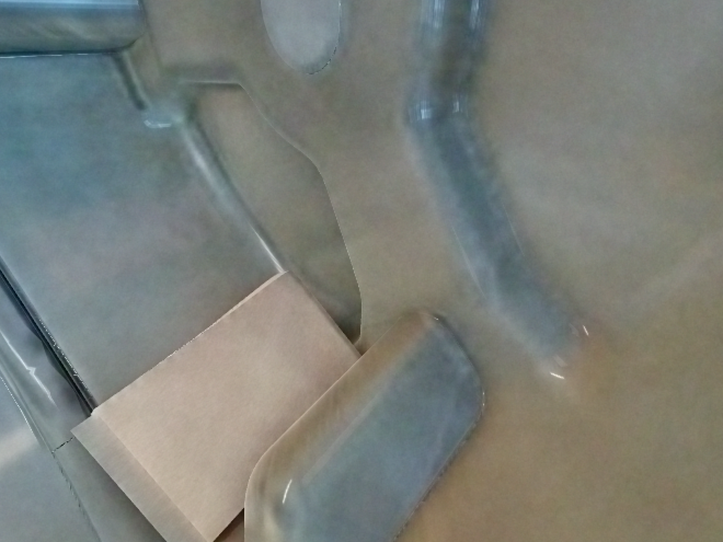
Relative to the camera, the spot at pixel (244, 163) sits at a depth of 16.8 cm.
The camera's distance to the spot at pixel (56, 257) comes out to 15.0 cm.
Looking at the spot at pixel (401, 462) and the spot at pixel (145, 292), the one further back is the spot at pixel (145, 292).
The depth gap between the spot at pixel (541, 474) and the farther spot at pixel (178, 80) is 7.8 cm.
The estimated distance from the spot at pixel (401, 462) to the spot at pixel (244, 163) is 13.6 cm.
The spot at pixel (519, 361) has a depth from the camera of 8.9 cm.
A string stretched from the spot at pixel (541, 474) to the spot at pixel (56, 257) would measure 17.2 cm.
